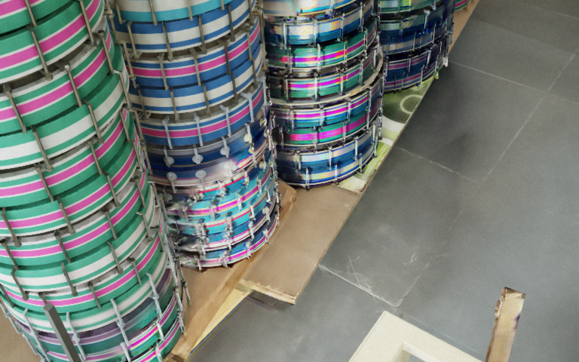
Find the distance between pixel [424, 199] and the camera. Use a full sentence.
The camera is separated from pixel [424, 199] by 2.05 m.
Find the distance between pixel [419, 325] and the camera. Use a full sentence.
The camera is separated from pixel [419, 325] by 1.73 m.
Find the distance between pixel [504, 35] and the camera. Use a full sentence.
The camera is separated from pixel [504, 35] by 2.69 m.
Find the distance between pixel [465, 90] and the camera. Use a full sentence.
The camera is separated from pixel [465, 90] by 2.44 m.
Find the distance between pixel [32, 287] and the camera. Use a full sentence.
The camera is separated from pixel [32, 287] by 1.20 m.
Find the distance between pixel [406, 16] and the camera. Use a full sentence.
The camera is separated from pixel [406, 16] by 2.09 m.
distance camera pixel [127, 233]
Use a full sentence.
The depth at pixel [127, 233] is 1.23 m.
